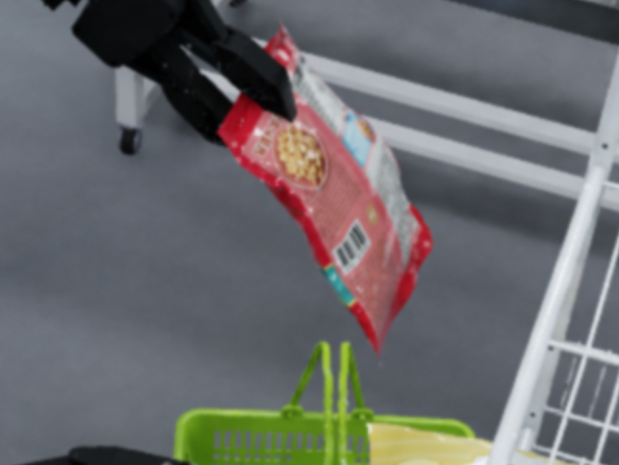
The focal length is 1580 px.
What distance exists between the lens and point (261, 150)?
1.148m

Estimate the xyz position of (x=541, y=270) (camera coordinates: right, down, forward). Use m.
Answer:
(0.343, 0.056, 2.324)

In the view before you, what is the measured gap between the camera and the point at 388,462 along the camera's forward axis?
114.0cm

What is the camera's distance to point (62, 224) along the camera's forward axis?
2335mm

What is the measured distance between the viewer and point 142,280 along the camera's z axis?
88.85 inches

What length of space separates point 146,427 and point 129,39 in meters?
0.989

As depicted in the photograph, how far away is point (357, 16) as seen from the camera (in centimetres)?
280.0

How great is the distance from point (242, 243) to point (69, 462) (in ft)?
5.294

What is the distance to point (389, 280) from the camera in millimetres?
1233

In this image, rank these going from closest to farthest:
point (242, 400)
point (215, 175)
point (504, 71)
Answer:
point (242, 400)
point (215, 175)
point (504, 71)

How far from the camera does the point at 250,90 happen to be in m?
1.164

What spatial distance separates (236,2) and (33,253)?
27.92 inches

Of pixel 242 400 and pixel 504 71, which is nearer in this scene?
pixel 242 400

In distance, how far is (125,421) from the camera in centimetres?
205.4

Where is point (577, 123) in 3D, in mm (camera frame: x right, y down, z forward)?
(445, -182, 2605)

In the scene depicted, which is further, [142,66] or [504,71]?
[504,71]

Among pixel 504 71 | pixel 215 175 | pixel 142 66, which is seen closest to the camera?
pixel 142 66

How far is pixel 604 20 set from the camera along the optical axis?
9.332 feet

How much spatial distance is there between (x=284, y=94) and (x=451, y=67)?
156.5 cm

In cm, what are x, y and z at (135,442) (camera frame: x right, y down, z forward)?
(-22.2, 26.9, 202.8)

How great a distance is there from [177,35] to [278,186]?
130mm

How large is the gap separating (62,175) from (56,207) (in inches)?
2.99

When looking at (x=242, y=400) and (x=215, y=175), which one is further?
(x=215, y=175)
